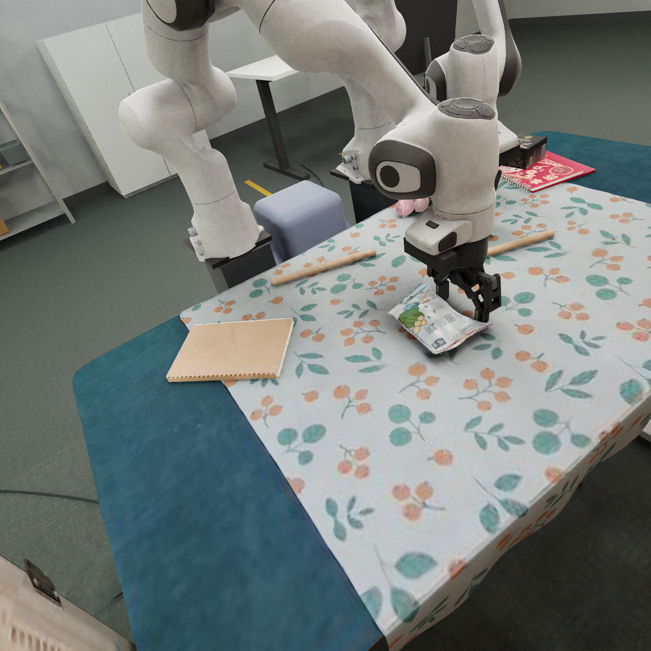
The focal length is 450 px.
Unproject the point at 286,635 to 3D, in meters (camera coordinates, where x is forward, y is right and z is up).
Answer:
(0.463, -0.040, -0.319)

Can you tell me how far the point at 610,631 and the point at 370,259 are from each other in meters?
0.985

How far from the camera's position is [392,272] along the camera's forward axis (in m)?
0.921

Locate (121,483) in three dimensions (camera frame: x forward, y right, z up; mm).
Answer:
(652, -295, -230)

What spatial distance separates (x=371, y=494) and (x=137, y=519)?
0.316 m

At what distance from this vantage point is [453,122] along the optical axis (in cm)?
55.3

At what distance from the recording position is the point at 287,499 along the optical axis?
1.903 ft

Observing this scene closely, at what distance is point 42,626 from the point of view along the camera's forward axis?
416 millimetres

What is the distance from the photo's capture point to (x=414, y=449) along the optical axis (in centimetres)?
59.8

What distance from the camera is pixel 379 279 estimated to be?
91.2 centimetres

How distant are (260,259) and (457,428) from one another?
0.702 m

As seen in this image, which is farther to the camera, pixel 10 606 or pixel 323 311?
pixel 323 311

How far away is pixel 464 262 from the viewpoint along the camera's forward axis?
675mm

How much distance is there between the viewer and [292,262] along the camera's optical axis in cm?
103.3

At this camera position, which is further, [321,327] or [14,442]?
[14,442]

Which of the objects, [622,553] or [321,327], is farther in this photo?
[622,553]

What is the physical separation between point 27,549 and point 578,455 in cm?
166.6
